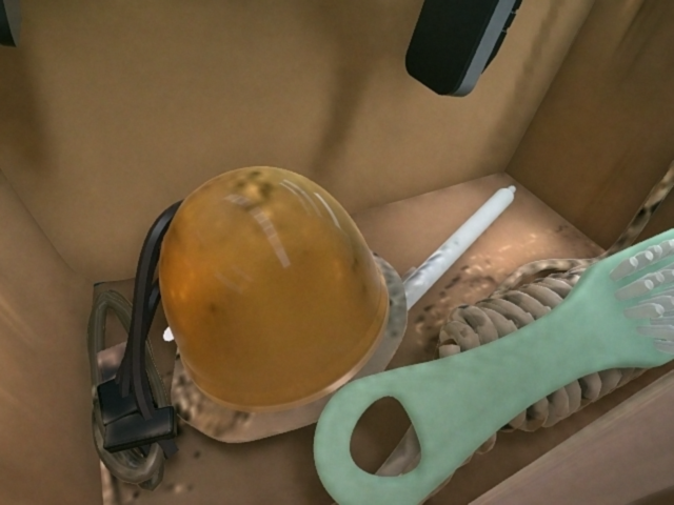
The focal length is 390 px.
From the black cable located at x=149, y=420 to the white pen located at x=413, y=289 it is 10.0cm.
Of the white pen located at x=413, y=289 and the black cable located at x=149, y=420, the one nearer the lens is the black cable.
A straight line from the spot at x=341, y=86 to the spot at x=572, y=54 would be 11.4cm long.
Looking through the camera, the spot at x=341, y=86 is about 14.2cm away.
The spot at x=408, y=177 sits 19.5cm from the camera.
